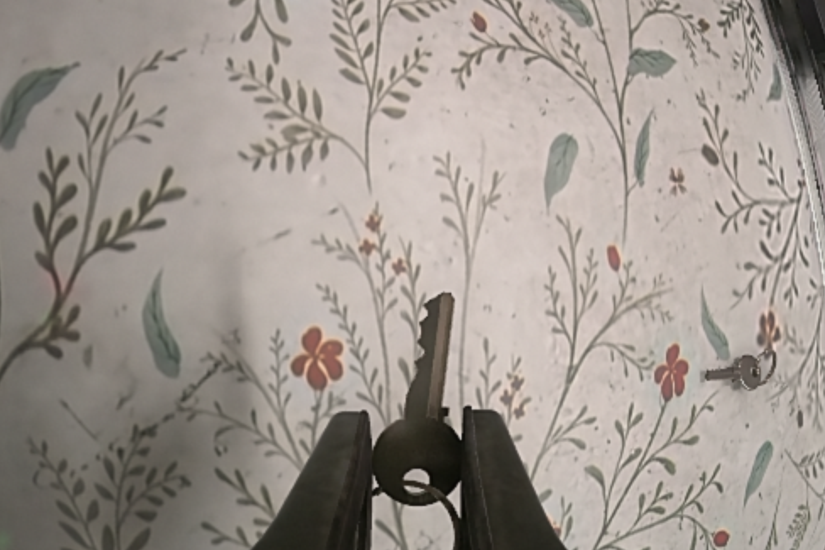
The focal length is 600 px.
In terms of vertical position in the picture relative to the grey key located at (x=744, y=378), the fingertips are further down.
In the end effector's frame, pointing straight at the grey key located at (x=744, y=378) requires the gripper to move down.
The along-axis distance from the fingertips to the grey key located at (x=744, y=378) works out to 8 centimeters.
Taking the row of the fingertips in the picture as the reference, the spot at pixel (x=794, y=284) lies above it.
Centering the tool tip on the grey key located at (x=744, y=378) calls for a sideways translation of 12 centimeters to the right.
